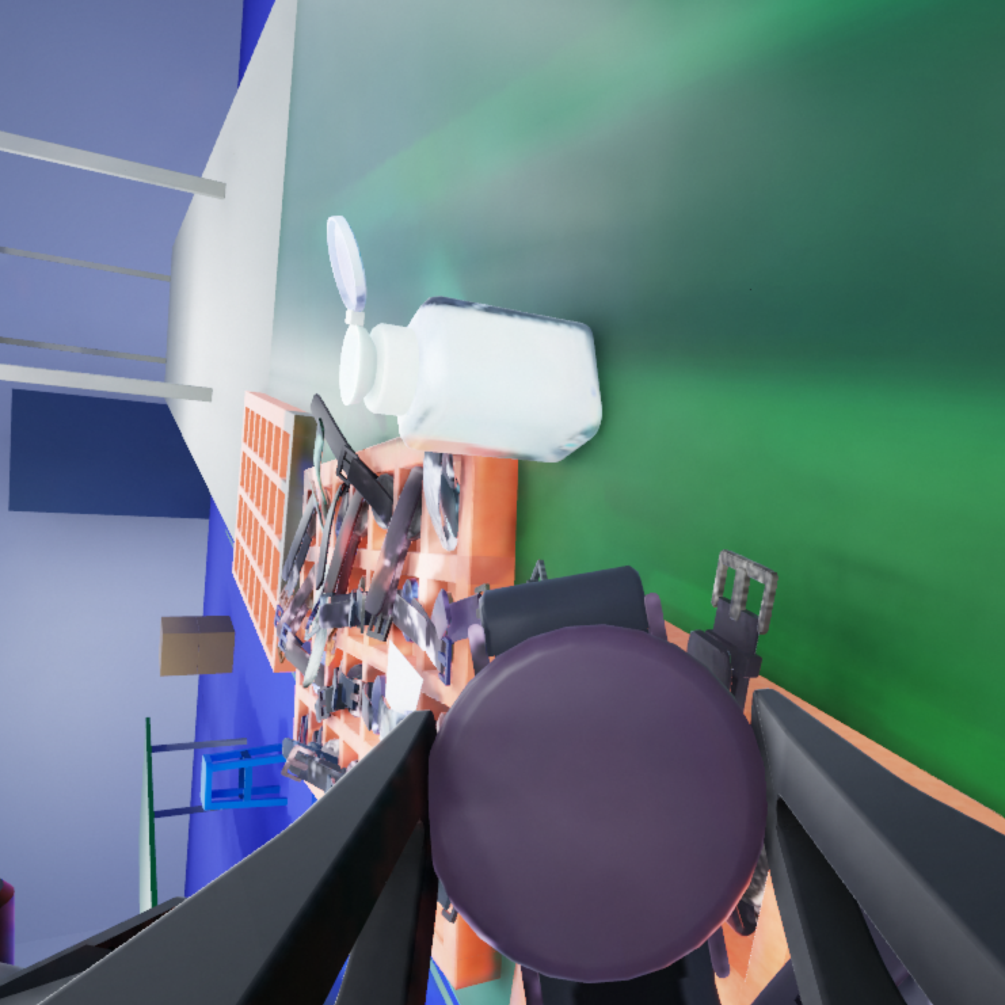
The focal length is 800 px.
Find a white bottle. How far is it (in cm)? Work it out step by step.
Pixel: (464, 364)
Opposite edges: (346, 319), (598, 430)
Size in pixels = √((598 − 346)² + (430 − 319)²) = 275 px
Actual size ≈ 12.6 cm
Distance = focal length × actual size ÷ size in pixels = 800 × 12.6 ÷ 275 = 36.7 cm
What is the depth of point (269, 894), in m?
0.065
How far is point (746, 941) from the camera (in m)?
0.266
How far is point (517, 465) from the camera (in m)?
0.473
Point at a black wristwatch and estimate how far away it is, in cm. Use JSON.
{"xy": [741, 634], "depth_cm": 23.9}
